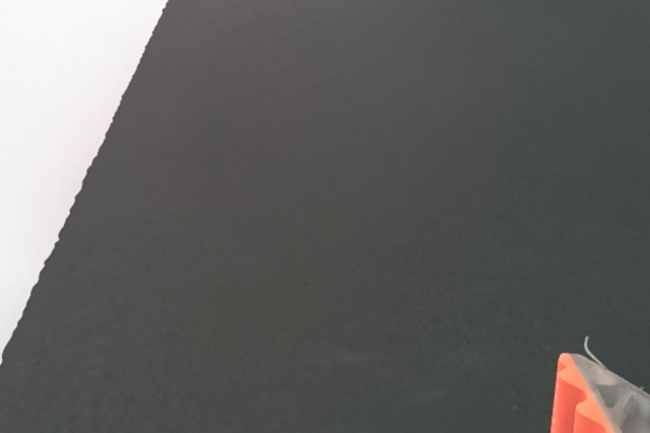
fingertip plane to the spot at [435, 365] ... 270 mm
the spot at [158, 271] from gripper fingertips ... 430 mm
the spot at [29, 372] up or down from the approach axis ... down
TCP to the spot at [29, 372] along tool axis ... 284 mm
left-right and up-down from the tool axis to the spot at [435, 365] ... right 87 mm; down 210 mm
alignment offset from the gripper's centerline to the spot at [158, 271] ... left 56 mm; down 218 mm
